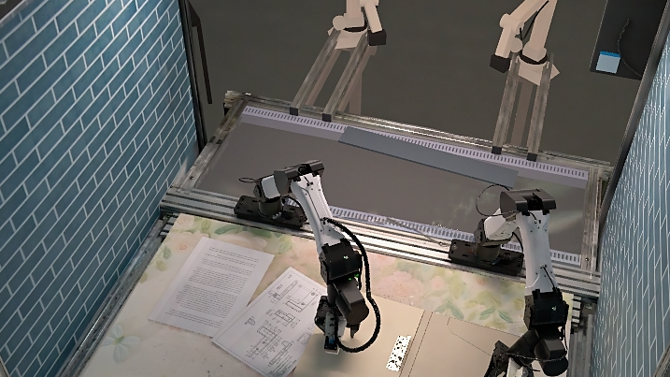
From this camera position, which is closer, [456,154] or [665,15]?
[665,15]

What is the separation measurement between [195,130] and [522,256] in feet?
3.447

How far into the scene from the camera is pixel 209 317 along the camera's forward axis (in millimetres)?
2001

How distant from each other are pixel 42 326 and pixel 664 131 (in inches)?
54.87

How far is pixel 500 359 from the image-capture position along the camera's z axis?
173.3 centimetres

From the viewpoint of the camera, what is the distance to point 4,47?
1492mm

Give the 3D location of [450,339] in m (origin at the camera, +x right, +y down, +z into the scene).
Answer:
(0.285, 0.371, 1.948)

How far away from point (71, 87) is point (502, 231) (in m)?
1.025

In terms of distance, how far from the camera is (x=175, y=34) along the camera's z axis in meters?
2.190

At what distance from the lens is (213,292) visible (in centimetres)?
206.1

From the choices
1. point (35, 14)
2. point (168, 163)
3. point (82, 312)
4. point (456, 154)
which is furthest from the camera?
point (456, 154)

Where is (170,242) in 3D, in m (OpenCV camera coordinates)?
(-0.439, 0.146, 2.193)

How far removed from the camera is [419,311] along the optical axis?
6.605ft

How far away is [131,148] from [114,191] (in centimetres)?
11.9

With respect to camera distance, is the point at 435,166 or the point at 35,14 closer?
the point at 35,14

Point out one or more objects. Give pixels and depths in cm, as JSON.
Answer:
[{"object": "white printed document", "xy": [204, 293], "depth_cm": 205.9}]

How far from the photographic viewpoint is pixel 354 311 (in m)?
1.756

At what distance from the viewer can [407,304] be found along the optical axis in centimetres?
203.3
